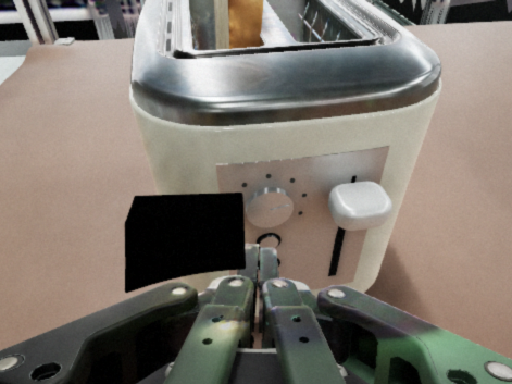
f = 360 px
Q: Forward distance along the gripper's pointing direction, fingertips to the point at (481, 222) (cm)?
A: 17.2 cm
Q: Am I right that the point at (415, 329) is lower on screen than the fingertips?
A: yes
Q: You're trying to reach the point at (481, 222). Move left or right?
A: right
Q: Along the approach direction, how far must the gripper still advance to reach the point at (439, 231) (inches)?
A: 6.4 in
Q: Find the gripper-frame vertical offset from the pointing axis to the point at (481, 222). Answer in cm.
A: 2.7 cm down
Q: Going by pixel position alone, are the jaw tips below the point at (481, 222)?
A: yes
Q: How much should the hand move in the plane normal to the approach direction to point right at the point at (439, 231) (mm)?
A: 165 mm right and 33 mm down
